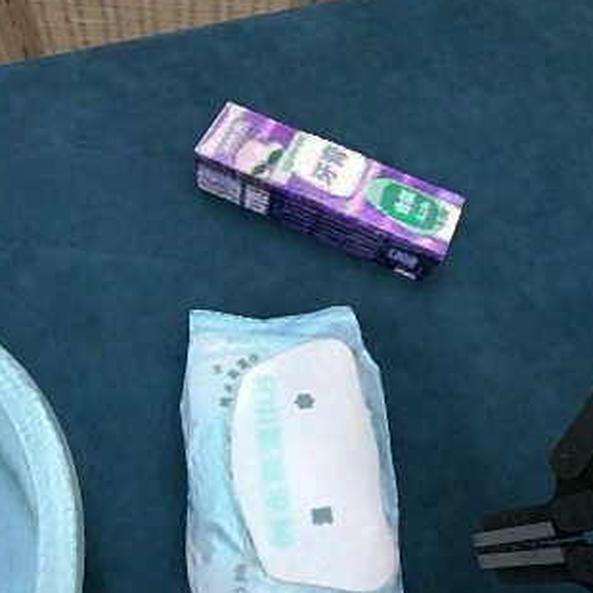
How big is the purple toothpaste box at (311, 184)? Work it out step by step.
True size ≈ 18.0 cm
Endpoints: (202, 139), (449, 242)
Apparent size = sqrt((449 - 202)^2 + (242 - 139)^2) = 268 px
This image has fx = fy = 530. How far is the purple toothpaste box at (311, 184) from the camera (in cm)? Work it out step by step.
Distance from the camera = focal length * true size / apparent size = 530 * 18.0 / 268 = 35.6 cm
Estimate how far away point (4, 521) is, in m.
0.286
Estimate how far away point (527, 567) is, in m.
0.209
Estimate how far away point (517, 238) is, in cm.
40.5
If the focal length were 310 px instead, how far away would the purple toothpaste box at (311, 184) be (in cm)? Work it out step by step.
Distance from the camera = focal length * true size / apparent size = 310 * 18.0 / 268 = 20.8 cm
